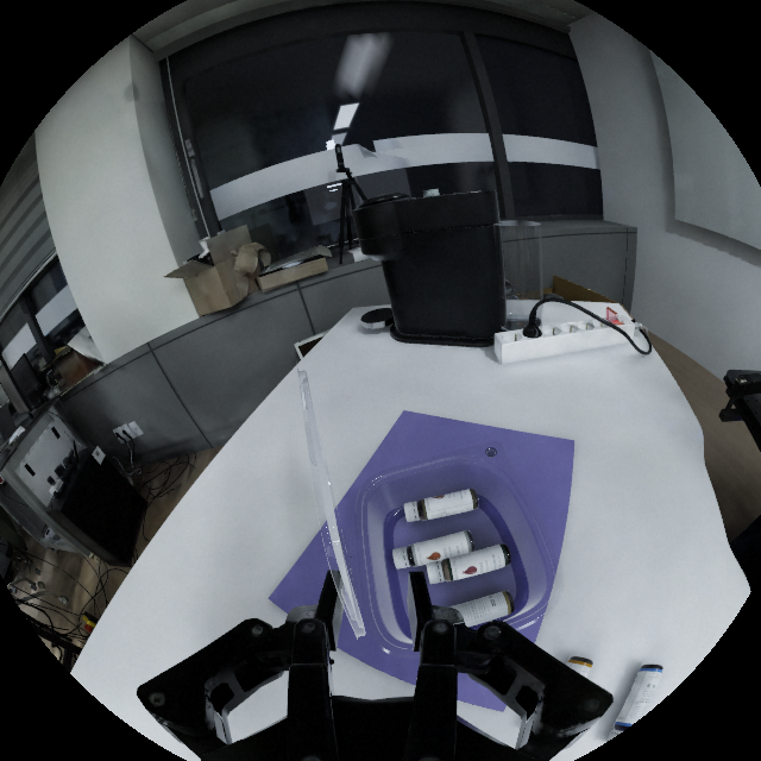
Determine whether the surface at (x=584, y=553) is within 6.4 inches of the end-effector fingertips.
Answer: No.
Given the gripper's current pointing direction, how far ahead of the fingertips is the white bottle at (x=466, y=566)? Use inches. Round it. Leave out the unit.
Answer: 4
How much should the claw move across and up or down to aim at the surface at (x=196, y=579)? Use inches. Round it. Leave out the unit. Use signs: + is right and down.
Answer: -9, +6
In which direction and by how much should the end effector translate sideways to align with the white bottle at (x=466, y=566)? Use inches. Round it. Leave out the unit. Positive means right.
Answer: +3
From the fingertips, how far forward (along the gripper axis) is the surface at (x=563, y=446)? Use inches. Round it. Leave out the unit.
Answer: 8
